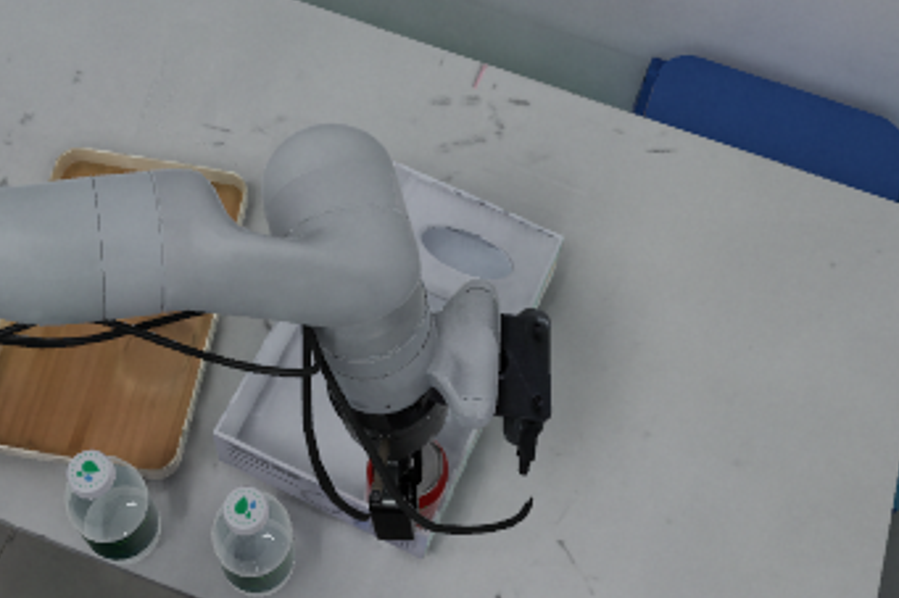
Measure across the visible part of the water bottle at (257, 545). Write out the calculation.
Real span ≈ 5.7 cm
Endpoints: (216, 556), (292, 537)
Apparent span = sqrt((292 - 216)^2 + (556 - 537)^2) = 78 px
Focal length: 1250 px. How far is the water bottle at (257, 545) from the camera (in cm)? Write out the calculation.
Distance from the camera = focal length * real span / apparent span = 1250 * 5.7 / 78 = 91.3 cm
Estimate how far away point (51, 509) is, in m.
1.067
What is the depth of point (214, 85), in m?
1.290
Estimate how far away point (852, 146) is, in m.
1.367
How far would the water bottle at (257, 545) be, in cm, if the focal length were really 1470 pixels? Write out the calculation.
Distance from the camera = focal length * real span / apparent span = 1470 * 5.7 / 78 = 107.4 cm
